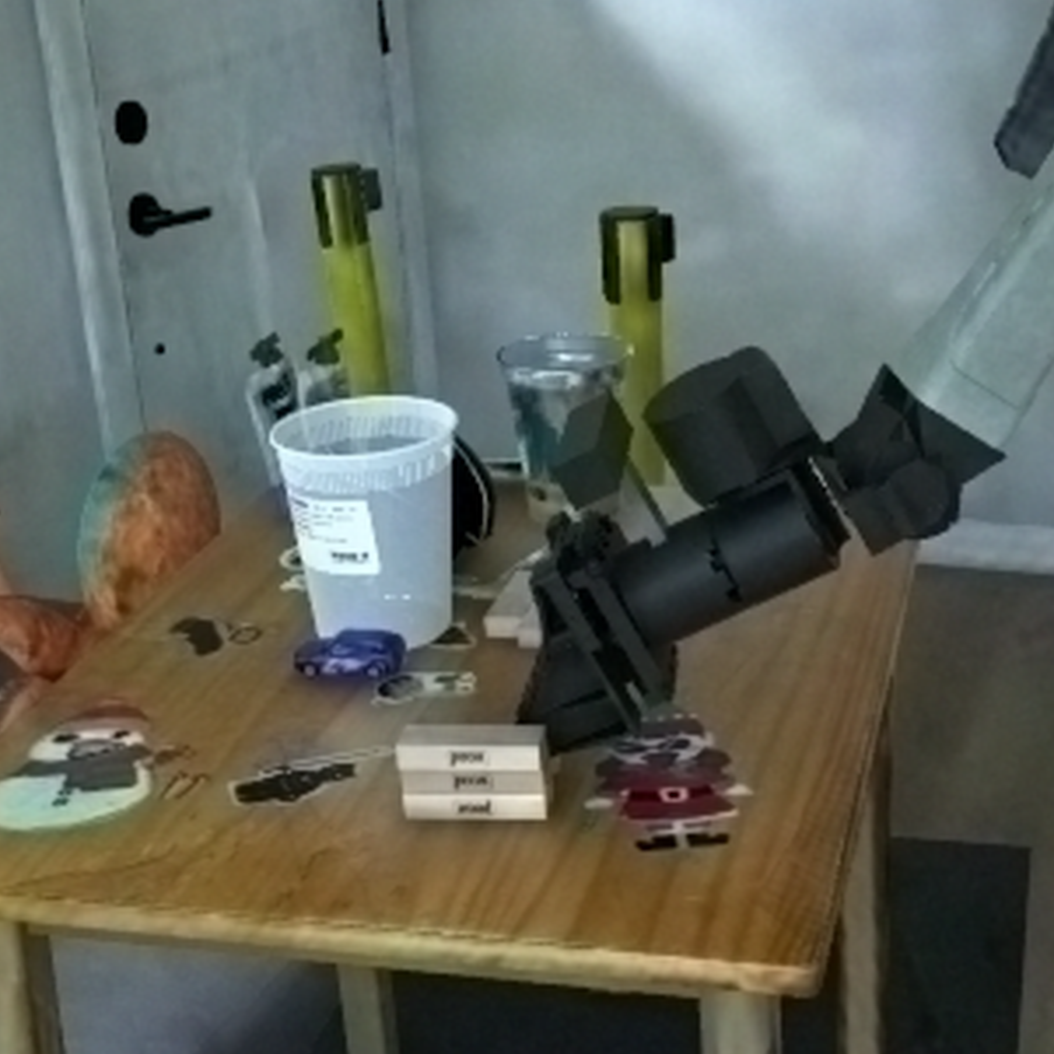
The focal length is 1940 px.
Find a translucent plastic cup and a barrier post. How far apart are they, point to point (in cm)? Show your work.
Translucent plastic cup: pixel (400, 474), depth: about 116.5 cm
Barrier post: pixel (344, 204), depth: about 255.1 cm
Difference in the image plane: about 42.3 cm
Depth difference = 255.1 - 116.5 = 138.6 cm
Straight-line distance = sqrt(difference in the image plane^2 + depth difference^2) = sqrt(42.3^2 + 138.6^2) = 144.9 cm
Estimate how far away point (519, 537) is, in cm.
138.6
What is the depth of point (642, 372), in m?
2.23
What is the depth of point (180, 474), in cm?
206.9
